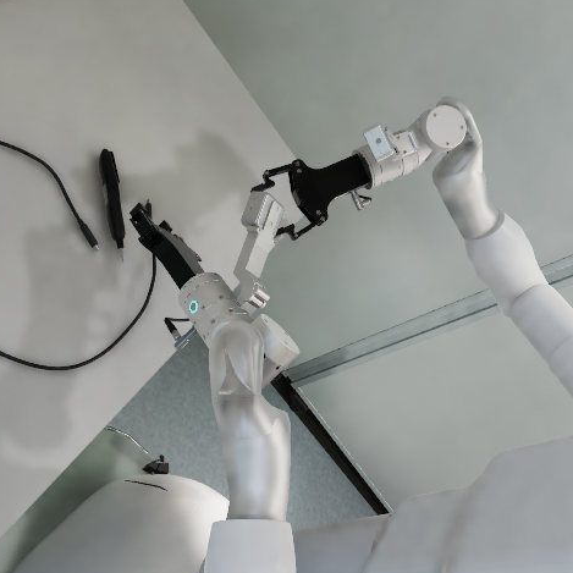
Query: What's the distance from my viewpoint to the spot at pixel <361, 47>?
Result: About 1451 millimetres.
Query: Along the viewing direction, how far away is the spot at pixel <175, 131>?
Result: About 1097 millimetres.
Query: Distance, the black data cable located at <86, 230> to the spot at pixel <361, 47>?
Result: About 794 millimetres.
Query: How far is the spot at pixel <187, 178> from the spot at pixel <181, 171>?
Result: About 14 millimetres.
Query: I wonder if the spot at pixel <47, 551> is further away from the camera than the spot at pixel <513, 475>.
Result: Yes.
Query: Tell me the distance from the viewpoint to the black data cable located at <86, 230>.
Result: About 904 millimetres.
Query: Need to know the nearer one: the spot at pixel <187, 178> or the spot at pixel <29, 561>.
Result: The spot at pixel <187, 178>.
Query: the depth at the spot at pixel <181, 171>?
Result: About 1075 millimetres.
